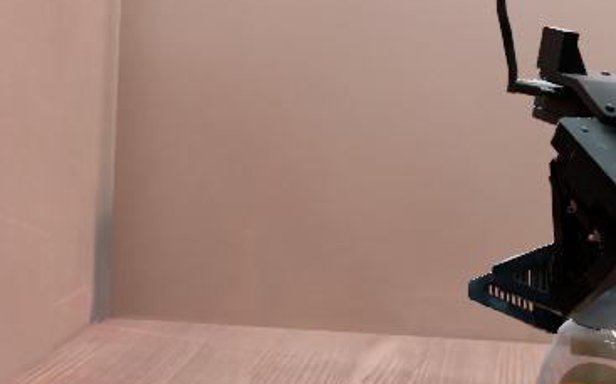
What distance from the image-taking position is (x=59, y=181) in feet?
4.16

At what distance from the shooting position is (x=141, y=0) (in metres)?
1.41

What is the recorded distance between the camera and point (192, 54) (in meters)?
1.40

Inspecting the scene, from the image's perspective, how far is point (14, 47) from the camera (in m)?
1.12

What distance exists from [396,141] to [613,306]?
0.85m

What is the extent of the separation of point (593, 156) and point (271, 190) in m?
0.95

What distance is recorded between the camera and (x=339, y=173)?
54.69 inches

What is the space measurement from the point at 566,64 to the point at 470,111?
820 millimetres

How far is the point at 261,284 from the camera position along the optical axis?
4.675ft

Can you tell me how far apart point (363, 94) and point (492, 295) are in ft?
1.91

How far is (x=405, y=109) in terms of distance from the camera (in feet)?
4.48

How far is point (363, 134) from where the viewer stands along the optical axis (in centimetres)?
137.8

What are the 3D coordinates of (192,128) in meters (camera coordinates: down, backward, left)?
(-0.087, -1.415, 0.156)

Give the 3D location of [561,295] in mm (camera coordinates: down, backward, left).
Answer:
(54, -535, -132)

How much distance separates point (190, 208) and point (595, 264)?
97.8 centimetres

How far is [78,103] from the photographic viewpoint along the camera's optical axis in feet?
4.27

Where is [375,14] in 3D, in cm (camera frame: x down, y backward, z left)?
(-23.6, -135.6, -8.9)
